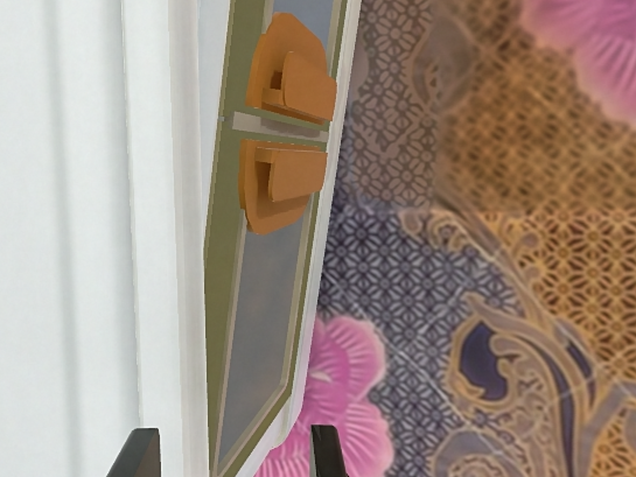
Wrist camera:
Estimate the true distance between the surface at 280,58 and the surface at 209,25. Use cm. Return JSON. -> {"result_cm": 8.3}
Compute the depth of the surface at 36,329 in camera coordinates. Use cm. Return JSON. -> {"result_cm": 20.7}
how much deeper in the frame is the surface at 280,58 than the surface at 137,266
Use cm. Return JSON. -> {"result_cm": 9.4}
